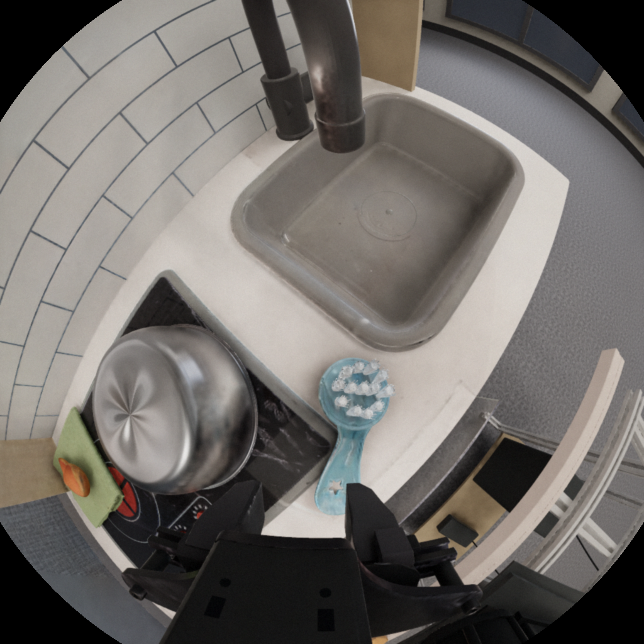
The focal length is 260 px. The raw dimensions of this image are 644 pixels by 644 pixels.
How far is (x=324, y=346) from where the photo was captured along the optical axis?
160 millimetres

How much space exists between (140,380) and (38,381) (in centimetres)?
18.9

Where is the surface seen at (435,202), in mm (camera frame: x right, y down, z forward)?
(120, -127, 238)

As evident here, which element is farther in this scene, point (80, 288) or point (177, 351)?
point (80, 288)

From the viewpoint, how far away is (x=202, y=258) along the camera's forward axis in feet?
0.61

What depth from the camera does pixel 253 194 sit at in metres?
0.19

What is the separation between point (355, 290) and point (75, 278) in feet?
0.81

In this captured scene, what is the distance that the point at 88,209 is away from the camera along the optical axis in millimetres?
123

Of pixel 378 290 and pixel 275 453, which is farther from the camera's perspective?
pixel 378 290

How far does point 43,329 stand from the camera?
133mm

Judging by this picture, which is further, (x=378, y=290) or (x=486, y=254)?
(x=378, y=290)

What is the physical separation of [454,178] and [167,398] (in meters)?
0.33

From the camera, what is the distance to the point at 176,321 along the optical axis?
0.17 meters

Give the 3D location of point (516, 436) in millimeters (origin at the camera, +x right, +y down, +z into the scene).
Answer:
(520, 308, 517)

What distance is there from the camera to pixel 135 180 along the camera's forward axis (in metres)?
0.14

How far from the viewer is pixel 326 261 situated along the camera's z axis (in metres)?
0.24

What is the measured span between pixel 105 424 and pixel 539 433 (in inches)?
43.16
